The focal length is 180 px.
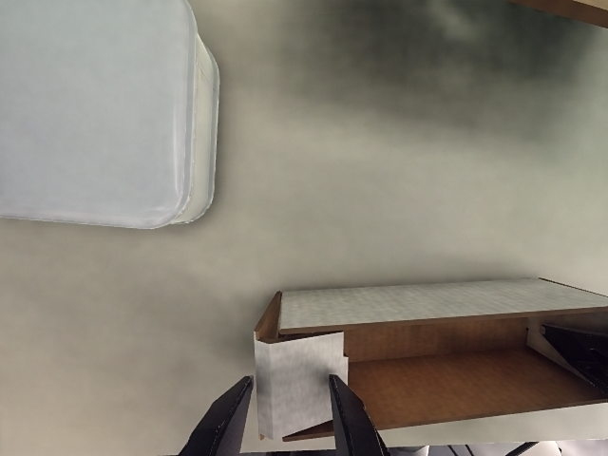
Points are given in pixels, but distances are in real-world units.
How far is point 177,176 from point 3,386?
0.541 ft

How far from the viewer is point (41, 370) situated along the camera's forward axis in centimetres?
10.1

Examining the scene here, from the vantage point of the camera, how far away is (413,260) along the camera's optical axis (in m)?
0.11

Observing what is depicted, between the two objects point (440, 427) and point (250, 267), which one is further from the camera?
point (440, 427)

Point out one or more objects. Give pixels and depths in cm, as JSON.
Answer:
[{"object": "cardboard box", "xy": [480, 351], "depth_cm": 12.2}]

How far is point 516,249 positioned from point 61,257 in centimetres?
26.9

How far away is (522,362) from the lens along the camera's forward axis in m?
0.11

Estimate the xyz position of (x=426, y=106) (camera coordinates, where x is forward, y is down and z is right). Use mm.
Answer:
(103, -69, 70)

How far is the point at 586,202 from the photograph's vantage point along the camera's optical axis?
4.70 inches

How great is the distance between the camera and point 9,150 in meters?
0.06

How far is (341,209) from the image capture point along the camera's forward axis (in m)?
0.11

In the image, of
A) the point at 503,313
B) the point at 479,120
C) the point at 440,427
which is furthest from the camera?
the point at 440,427

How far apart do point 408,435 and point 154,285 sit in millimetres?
198

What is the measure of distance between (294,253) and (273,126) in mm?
71

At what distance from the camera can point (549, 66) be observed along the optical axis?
0.11m

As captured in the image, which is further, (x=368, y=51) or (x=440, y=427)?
(x=440, y=427)

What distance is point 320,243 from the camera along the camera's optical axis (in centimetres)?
10.7

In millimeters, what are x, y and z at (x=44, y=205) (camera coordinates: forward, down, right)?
(63, -8, -90)
